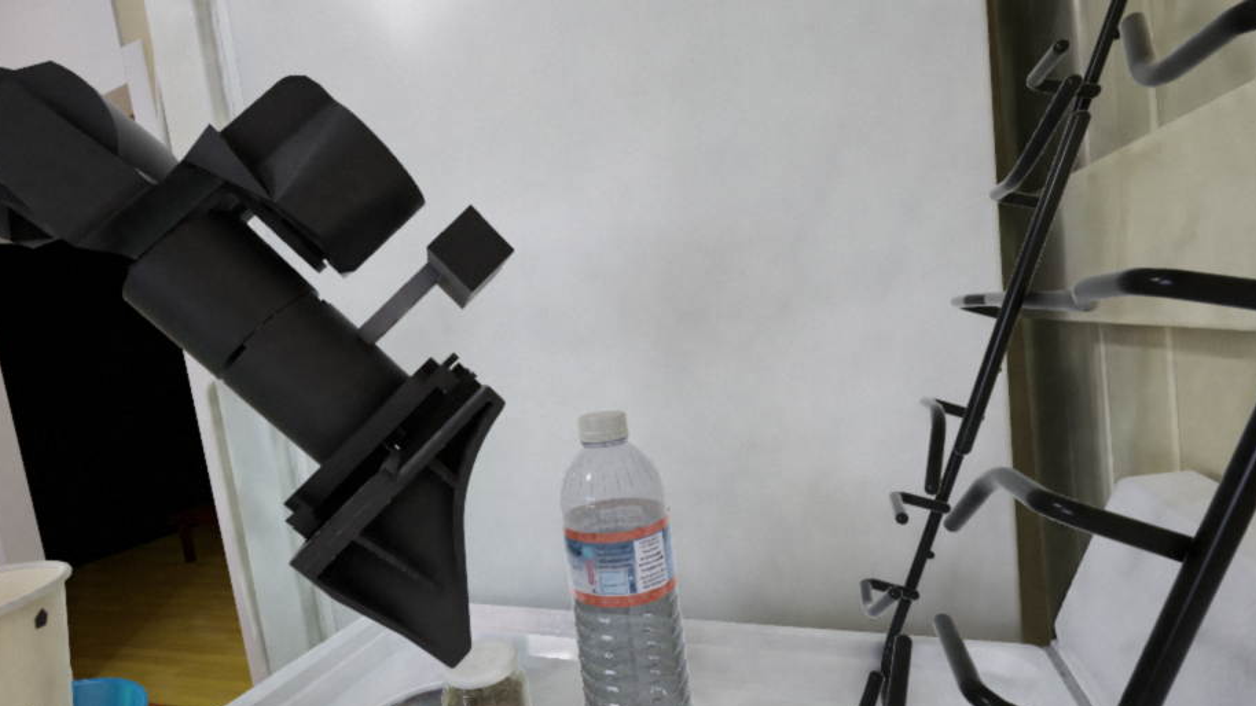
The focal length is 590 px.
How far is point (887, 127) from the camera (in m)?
0.396
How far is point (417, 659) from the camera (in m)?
0.482
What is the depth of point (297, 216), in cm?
24.0
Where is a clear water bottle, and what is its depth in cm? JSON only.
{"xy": [616, 572], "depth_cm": 31.5}
